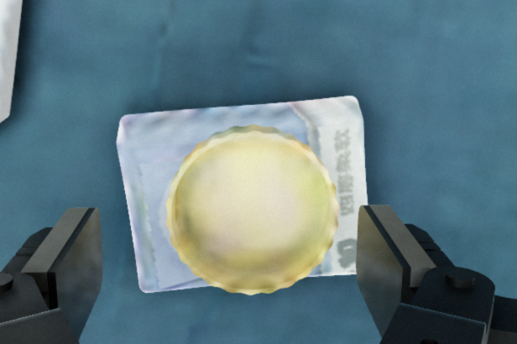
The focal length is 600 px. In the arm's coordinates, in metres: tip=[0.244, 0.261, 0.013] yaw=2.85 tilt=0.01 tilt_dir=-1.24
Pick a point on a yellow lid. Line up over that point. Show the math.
Yellow lid: pixel (266, 200)
Spot straight below the gripper: (230, 209)
Gap right in the image ≈ 0.011 m
Gap up in the image ≈ 0.003 m
Image right, in the arm's axes = (cos(yaw), sin(yaw)) = (cos(2.85), sin(2.85)) = (-0.958, 0.287)
Image up, in the arm's axes = (-sin(yaw), cos(yaw)) = (-0.287, -0.958)
Move = gap right × image right + gap up × image up = 0.011 × (-0.958, 0.287) + 0.003 × (-0.287, -0.958) = (-0.011, 0.000) m
Goal = tip + move = (0.244, 0.261) + (-0.011, 0.000) = (0.233, 0.261) m
Distance to move = √((-0.011)² + 0.000²) = 0.011 m
Already lined up (within 0.02 m)? 0.011 < 0.02, so yes
